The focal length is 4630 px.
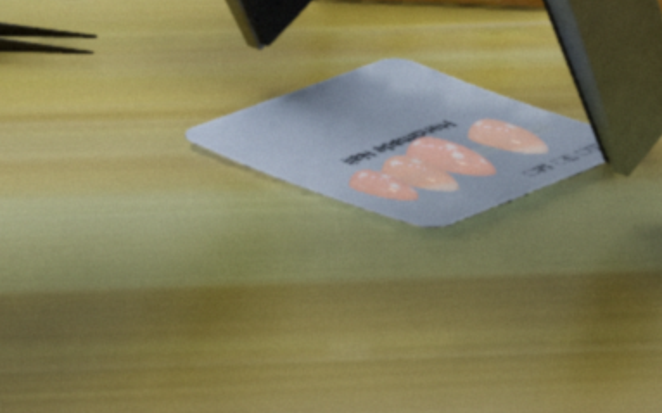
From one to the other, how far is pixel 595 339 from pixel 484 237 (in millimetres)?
55

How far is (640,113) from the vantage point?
969mm

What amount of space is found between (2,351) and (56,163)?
10.0cm

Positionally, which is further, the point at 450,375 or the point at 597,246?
the point at 597,246

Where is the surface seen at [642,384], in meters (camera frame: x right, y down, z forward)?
(0.060, 0.035, 0.899)

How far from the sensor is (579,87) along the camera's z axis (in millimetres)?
959

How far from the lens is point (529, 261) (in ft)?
3.131

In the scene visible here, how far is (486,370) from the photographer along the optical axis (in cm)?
90.2

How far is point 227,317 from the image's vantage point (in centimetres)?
92.1

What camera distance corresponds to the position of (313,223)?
3.177ft

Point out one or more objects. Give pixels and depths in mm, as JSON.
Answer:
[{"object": "white nail display card", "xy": [453, 163], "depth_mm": 994}]

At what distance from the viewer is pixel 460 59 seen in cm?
106.4

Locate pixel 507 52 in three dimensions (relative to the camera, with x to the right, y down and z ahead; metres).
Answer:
(0.041, -0.036, 1.070)

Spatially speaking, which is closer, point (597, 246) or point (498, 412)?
point (498, 412)

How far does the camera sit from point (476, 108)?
3.384 ft

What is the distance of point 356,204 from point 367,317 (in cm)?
5.5

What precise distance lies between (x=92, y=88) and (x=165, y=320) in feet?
0.425
